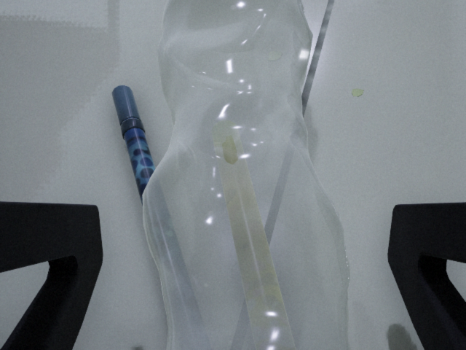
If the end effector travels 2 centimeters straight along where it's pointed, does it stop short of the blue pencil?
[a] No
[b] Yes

b

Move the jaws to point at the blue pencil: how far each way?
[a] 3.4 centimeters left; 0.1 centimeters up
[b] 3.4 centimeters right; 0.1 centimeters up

a

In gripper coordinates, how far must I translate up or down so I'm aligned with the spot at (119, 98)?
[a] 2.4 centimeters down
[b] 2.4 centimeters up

b

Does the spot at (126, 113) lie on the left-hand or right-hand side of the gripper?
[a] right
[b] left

b

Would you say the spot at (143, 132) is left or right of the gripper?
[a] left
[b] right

a

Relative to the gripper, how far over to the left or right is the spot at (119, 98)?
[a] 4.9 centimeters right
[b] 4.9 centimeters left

b

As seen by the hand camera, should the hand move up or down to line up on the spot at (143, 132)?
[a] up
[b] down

a

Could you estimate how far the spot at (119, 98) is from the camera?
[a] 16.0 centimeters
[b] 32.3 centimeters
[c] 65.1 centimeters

a

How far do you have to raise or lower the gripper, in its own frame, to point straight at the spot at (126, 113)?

1.9 centimeters up

